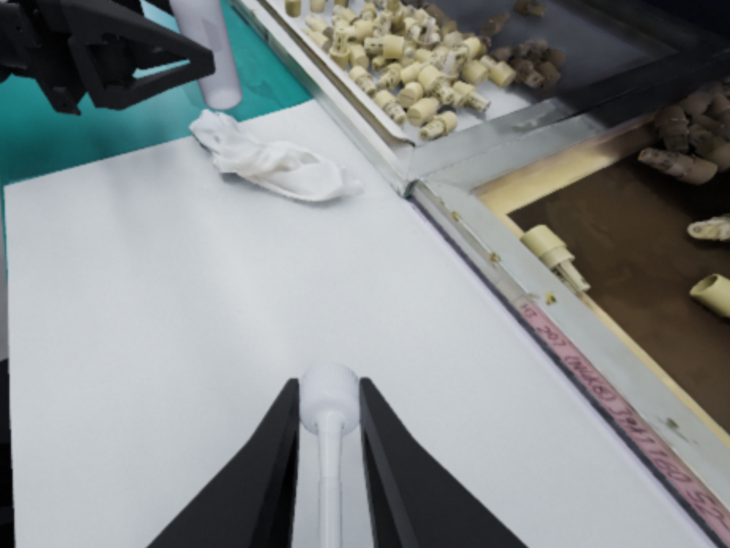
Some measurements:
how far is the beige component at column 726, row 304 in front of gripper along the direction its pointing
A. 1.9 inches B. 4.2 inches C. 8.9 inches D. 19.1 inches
B
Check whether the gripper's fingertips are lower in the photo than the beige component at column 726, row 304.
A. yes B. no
A
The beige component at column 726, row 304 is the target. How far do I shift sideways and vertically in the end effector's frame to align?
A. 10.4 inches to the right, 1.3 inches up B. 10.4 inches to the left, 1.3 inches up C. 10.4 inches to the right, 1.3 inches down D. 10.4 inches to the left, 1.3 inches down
C
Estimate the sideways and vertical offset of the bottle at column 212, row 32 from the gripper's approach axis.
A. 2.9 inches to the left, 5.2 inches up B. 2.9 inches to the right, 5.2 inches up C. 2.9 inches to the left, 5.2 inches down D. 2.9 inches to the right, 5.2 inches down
A
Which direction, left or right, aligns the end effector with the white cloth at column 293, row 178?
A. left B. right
A
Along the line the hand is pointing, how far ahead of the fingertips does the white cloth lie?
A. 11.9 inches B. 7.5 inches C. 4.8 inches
B
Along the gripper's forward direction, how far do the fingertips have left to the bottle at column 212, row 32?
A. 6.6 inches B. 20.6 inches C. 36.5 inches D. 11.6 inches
A
